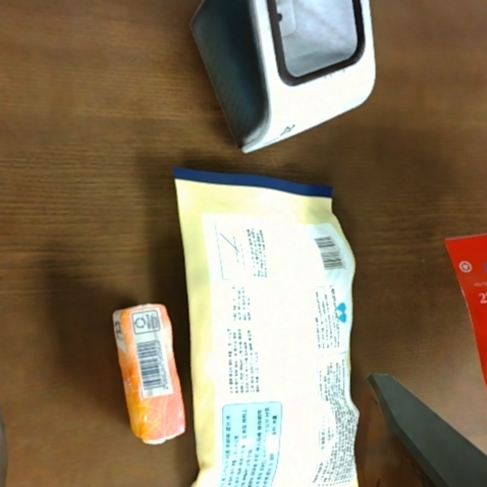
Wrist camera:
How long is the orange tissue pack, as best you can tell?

74 millimetres.

